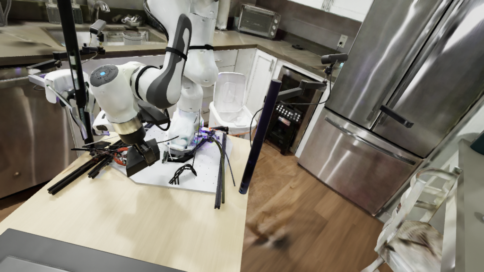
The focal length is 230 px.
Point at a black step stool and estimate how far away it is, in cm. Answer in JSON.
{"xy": [282, 136], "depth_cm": 243.9}
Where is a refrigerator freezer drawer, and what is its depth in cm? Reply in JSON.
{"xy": [340, 165], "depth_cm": 206.6}
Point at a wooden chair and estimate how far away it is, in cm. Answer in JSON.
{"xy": [409, 238], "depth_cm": 107.8}
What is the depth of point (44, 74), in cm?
118.3
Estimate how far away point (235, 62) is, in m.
2.283
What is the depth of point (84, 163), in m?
0.906
